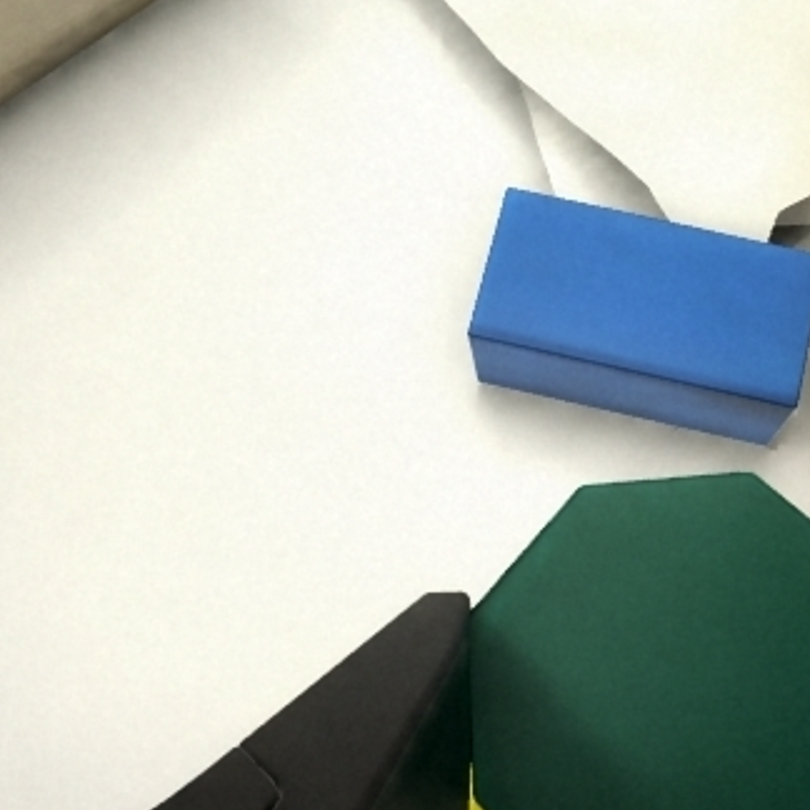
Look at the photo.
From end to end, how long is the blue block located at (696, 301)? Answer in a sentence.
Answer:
I make the blue block located at (696, 301) about 5.9 centimeters.
